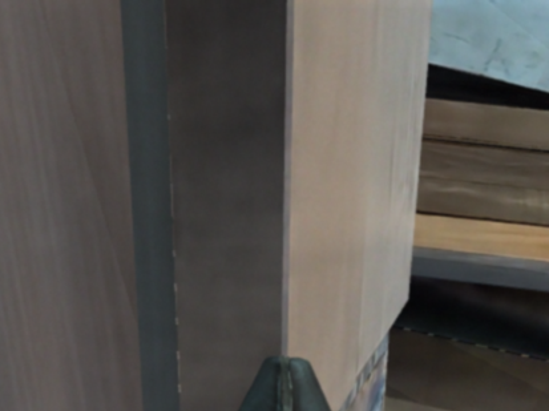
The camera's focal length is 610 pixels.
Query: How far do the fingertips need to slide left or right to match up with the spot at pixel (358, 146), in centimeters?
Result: right 2.0 cm
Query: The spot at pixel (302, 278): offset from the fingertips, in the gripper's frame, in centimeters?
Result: right 0.4 cm, down 1.2 cm and forward 4.8 cm
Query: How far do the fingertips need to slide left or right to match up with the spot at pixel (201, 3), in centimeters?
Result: left 1.7 cm
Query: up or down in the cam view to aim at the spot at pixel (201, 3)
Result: up
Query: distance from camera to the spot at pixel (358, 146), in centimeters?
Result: 17.0 cm
